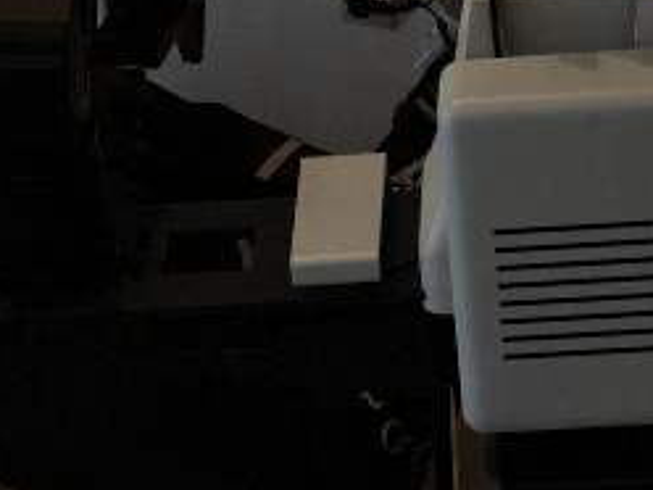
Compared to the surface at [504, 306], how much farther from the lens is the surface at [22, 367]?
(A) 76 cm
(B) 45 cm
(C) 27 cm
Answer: (B)
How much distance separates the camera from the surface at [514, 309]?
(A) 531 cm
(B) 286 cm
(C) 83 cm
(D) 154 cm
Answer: (B)
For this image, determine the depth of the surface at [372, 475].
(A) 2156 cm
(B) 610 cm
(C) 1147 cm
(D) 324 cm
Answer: (D)
